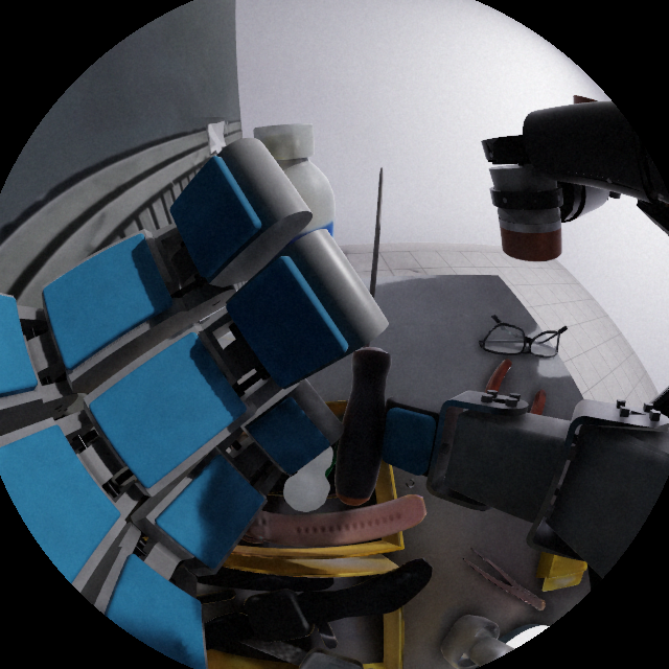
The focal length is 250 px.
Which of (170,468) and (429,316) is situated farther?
(429,316)

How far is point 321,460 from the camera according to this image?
0.442 feet

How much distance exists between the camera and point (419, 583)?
7.1 centimetres

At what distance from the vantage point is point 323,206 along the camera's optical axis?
13.7 cm

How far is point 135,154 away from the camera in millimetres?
120

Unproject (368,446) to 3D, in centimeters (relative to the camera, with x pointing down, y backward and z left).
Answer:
(4.0, -8.2, -1.2)

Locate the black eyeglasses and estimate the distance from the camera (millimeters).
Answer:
(545,341), 232 millimeters

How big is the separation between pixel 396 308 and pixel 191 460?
0.874 ft

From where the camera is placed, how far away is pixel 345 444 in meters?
0.085

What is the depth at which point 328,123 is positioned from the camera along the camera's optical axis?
1.239m

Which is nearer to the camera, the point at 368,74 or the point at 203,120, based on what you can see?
the point at 203,120

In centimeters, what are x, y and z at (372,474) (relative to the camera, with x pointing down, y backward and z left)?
(5.1, -8.0, -1.4)

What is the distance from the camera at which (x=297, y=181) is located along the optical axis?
12.3 cm

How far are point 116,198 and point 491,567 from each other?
1.286ft

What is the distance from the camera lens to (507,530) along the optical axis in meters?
0.121

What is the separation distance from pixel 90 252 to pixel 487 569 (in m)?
0.352

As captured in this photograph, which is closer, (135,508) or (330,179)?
(135,508)
